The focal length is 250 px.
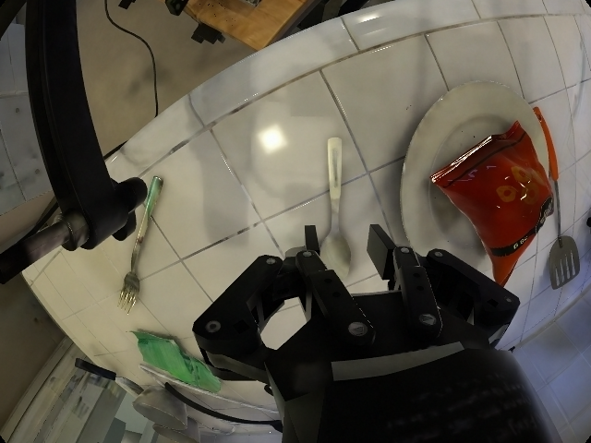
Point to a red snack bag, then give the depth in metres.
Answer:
(516, 211), 0.149 metres

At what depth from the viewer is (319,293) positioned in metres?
0.092

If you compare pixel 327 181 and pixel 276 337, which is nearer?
pixel 327 181

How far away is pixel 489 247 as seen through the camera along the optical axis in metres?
0.181

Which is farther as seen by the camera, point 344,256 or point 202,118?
point 344,256

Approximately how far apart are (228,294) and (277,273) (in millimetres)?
27

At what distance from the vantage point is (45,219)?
0.112 m

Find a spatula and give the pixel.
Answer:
[558,255]

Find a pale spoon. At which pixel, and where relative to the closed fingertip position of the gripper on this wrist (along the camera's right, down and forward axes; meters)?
(329, 248), offset (0.001, 0.017, 0.078)

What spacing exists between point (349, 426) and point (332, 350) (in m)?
0.038

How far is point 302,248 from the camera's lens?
0.142 metres

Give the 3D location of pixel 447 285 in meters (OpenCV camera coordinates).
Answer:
(0.084, 0.036, 0.119)

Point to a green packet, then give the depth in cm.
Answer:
(160, 350), 32.3 cm

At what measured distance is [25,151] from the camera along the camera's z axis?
81.6 cm

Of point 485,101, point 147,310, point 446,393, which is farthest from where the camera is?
point 147,310

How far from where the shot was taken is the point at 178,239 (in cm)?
25.7

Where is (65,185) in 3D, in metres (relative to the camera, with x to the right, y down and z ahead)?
(-0.096, -0.015, 0.073)

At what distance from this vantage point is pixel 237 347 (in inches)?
2.96

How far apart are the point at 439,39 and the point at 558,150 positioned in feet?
0.763

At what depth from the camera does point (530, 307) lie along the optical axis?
11.81 inches

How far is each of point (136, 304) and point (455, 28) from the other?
52.0 cm
